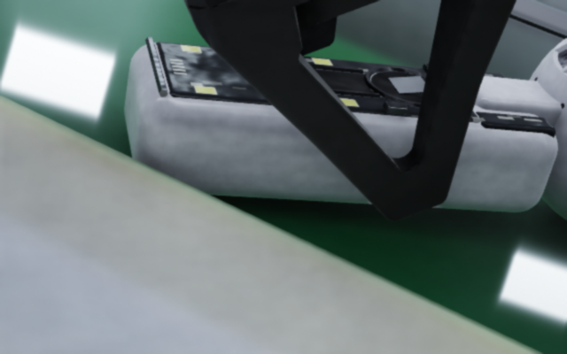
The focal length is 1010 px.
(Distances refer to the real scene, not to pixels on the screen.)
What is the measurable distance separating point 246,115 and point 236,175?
16 mm

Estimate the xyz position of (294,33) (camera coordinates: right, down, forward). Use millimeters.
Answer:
(2, -26, 182)

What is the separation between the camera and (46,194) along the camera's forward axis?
0.708 ft

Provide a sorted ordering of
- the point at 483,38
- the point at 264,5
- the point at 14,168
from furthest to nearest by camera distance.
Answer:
the point at 14,168 → the point at 483,38 → the point at 264,5

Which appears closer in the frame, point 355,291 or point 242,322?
point 242,322

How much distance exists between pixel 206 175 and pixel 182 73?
0.088ft

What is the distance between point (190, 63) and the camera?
0.26 m

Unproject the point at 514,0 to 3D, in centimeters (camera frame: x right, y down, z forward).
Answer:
(4.4, -3.4, 19.5)

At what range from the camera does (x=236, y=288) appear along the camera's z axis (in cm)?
20.4

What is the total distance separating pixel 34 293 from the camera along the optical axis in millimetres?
185

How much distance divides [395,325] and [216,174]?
6.4 centimetres

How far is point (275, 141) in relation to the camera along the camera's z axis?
247mm

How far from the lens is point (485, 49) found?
203 millimetres

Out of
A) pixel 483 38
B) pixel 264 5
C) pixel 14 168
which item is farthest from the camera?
pixel 14 168

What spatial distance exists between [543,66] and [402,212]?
0.09m

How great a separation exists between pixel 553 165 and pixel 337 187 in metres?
0.07

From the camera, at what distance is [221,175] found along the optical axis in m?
0.25

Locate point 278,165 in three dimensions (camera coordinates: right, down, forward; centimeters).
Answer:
(-0.1, -0.3, 25.0)

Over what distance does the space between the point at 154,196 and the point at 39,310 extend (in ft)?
0.17

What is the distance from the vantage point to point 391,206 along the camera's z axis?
228 mm

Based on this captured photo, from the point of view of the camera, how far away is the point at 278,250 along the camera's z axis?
0.22 m

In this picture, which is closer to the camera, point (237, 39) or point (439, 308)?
point (237, 39)

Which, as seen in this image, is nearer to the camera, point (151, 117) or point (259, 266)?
point (259, 266)
